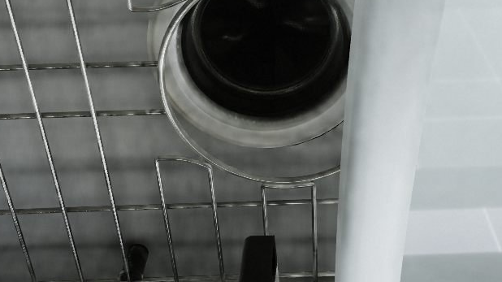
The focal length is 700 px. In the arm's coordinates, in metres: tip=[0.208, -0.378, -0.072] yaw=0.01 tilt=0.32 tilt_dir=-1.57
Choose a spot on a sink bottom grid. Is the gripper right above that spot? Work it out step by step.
Sink bottom grid: at (139, 252)
Spot straight below the gripper: (400, 225)
Error right in the image ~ -0.116 m
Error up in the image ~ -0.173 m
Image right, in the arm's axes = (cos(yaw), sin(yaw)) = (cos(0.01), sin(0.01)) = (1.000, 0.010)
Image up, in the arm's axes = (-sin(yaw), cos(yaw)) = (-0.010, 1.000)
Move = error right * image right + error up * image up = -0.116 * (1.000, 0.010) + (-0.173) * (-0.010, 1.000) = (-0.114, -0.174) m
Target = tip + move = (0.208, -0.378) + (-0.114, -0.174) = (0.094, -0.552) m
Distance to move = sqrt((-0.114)**2 + (-0.174)**2) = 0.208 m
Lined up (within 0.02 m)? 0.208 >= 0.02, so no
